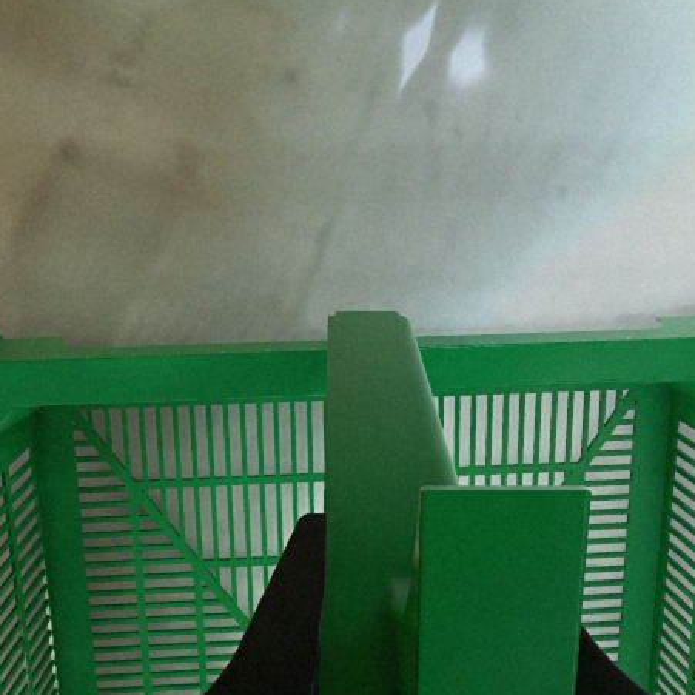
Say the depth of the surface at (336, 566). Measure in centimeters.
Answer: roughly 10.8 centimeters
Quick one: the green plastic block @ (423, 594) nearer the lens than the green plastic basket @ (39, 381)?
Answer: yes
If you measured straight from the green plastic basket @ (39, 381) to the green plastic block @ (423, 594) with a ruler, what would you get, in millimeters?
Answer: roughly 225 millimeters
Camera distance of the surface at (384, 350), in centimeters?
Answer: roughly 18.9 centimeters
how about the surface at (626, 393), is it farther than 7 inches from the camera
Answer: yes
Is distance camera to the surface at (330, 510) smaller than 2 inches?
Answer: no
